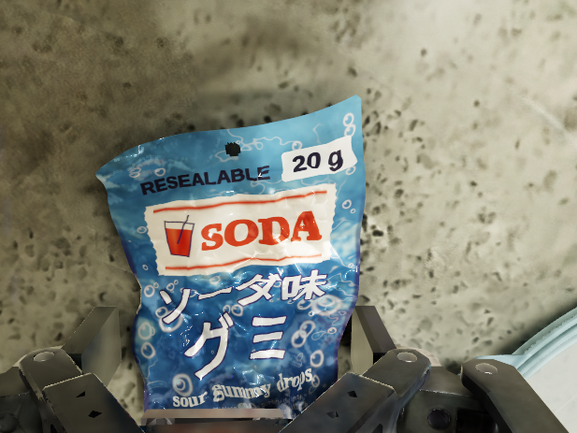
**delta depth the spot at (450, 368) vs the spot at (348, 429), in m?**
Around 0.089 m.

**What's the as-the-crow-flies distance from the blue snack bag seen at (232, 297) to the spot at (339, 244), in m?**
Around 0.039 m.

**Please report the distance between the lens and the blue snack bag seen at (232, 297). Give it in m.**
Around 0.166 m.

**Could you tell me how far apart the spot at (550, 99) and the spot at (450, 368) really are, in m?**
Around 0.098 m.

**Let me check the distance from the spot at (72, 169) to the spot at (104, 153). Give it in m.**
Around 0.012 m.

